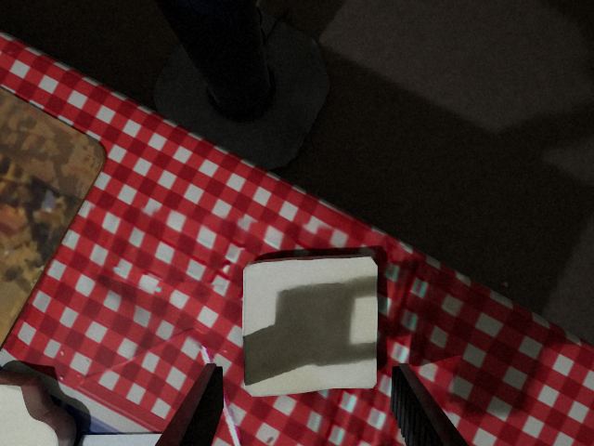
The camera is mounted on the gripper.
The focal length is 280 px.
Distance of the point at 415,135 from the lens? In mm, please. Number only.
914

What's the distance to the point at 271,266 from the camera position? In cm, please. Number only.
13.9

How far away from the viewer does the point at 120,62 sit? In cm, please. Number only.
92.2

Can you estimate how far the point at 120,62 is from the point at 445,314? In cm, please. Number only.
116.2

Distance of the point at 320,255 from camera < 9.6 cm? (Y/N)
N

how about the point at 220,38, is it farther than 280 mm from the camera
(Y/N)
Y

